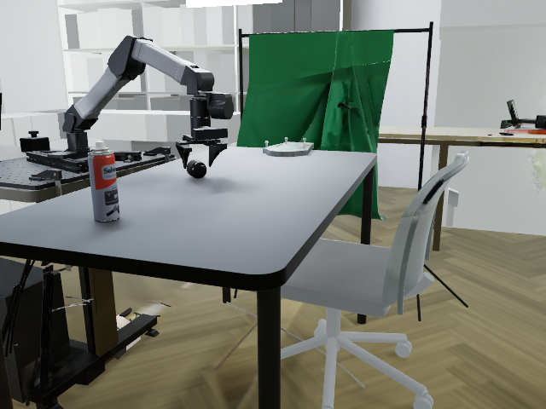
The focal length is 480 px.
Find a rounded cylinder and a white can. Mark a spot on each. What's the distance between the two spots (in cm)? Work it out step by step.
Rounded cylinder: at (193, 170), depth ≈ 140.0 cm
White can: at (103, 159), depth ≈ 96.3 cm
Offset across the image ≈ 10.8 cm
Depth offset = 140.0 - 96.3 = 43.7 cm
Total distance = √(offset across the image² + depth offset²) = √(10.8² + 43.7²) = 45.0 cm
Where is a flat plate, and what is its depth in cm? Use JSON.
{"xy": [293, 151], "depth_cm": 180.7}
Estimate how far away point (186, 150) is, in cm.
131.0
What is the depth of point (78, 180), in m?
1.37
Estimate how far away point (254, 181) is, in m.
1.39
